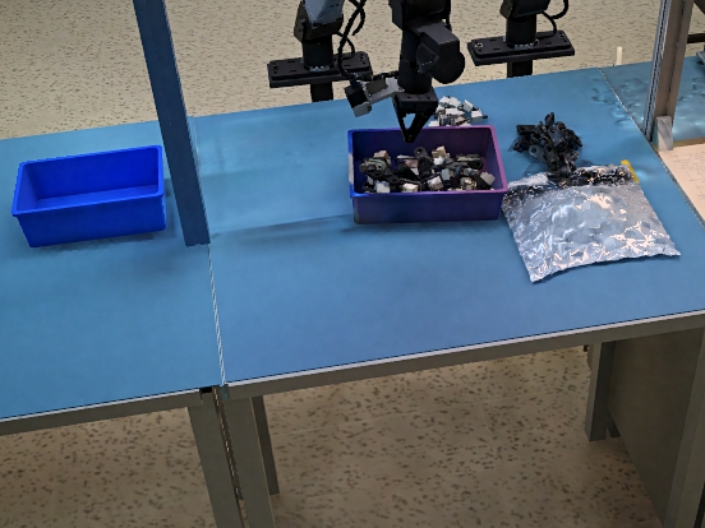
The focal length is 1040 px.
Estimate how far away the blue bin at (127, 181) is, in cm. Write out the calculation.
Actual size ≈ 24.3 cm
Opposite edges: (11, 206), (164, 187)
Size in the image = √((164 - 11)² + (206 - 187)²) = 154 px
Distance from the camera = focal length · actual size / size in the image = 1040 · 24.3 / 154 = 164.1 cm
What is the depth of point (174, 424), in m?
2.499
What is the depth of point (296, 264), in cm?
165.7
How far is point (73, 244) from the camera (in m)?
1.718
